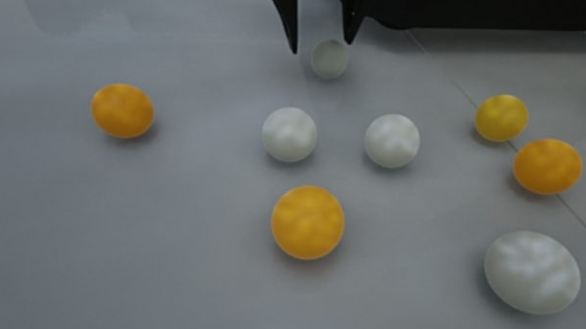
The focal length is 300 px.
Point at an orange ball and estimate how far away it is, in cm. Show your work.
Position in the image: (539, 177)
Edges: (547, 138), (547, 194)
Apparent size = 194 − 138 = 56 px
Actual size ≈ 3.9 cm
Distance from the camera = focal length × actual size / apparent size = 300 × 3.9 / 56 = 20.9 cm
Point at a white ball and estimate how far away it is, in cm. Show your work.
Position in the image: (538, 278)
Edges: (514, 307), (549, 237)
Apparent size = √((549 − 514)² + (307 − 237)²) = 78 px
Actual size ≈ 3.8 cm
Distance from the camera = focal length × actual size / apparent size = 300 × 3.8 / 78 = 14.6 cm
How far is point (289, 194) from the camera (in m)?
0.160
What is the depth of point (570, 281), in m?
0.137
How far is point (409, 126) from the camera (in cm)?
21.3
